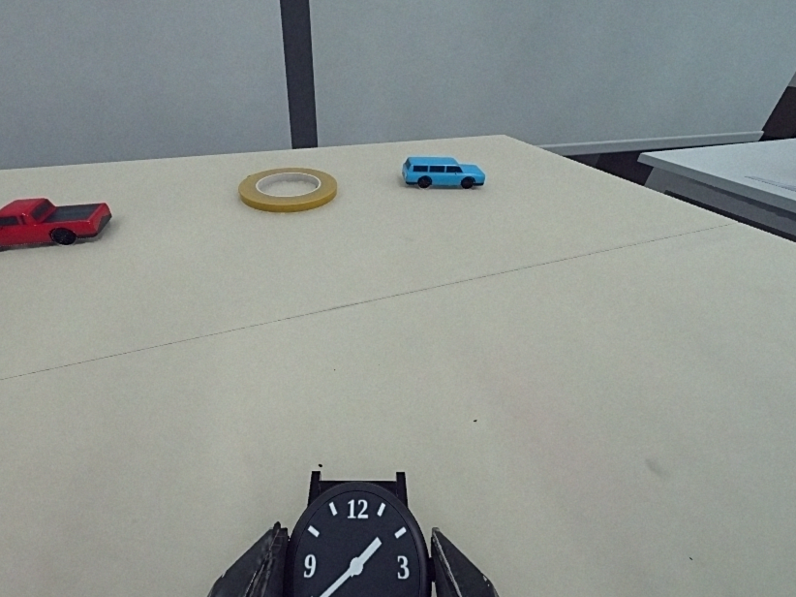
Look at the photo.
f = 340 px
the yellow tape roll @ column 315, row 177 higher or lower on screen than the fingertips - higher
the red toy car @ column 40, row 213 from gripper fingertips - 14.4 inches
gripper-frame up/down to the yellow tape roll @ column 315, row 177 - up by 5.1 inches
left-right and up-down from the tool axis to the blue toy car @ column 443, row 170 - right by 4.1 inches; up by 5.5 inches
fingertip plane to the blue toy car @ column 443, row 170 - 13.8 inches
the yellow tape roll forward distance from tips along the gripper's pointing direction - 13.9 inches
